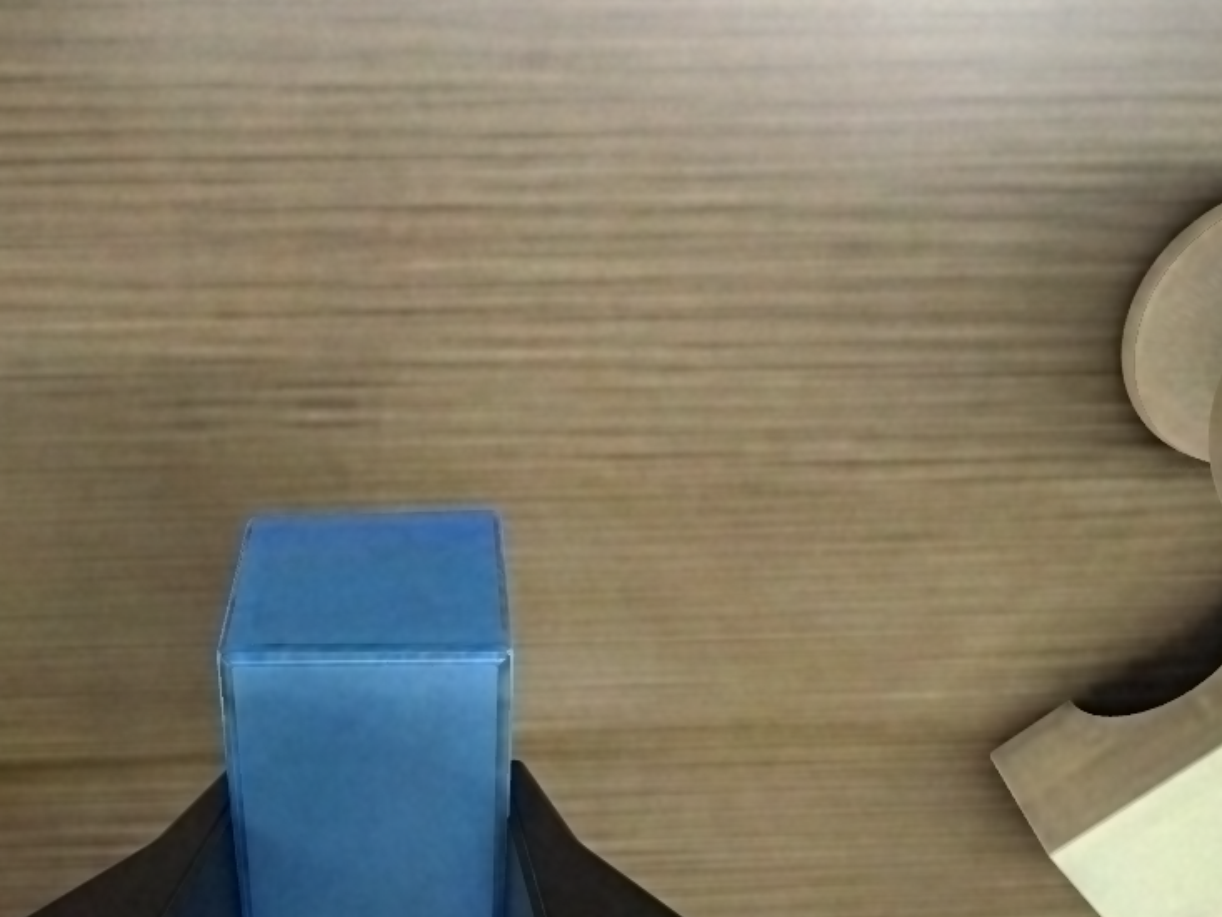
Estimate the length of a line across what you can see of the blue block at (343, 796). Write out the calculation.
Physical span ≈ 3.0 cm
Edge pixels: (230, 799), (509, 794)
Span in the image = √((509 − 230)² + (799 − 794)²) = 279 px
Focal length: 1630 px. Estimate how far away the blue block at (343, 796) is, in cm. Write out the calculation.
Depth = focal length × physical span / span in the image = 1630 × 3.0 / 279 = 17.5 cm
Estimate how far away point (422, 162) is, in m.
0.221
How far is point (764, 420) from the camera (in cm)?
24.0
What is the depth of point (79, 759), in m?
0.263
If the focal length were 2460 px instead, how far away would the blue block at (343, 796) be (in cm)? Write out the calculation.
Depth = focal length × physical span / span in the image = 2460 × 3.0 / 279 = 26.5 cm
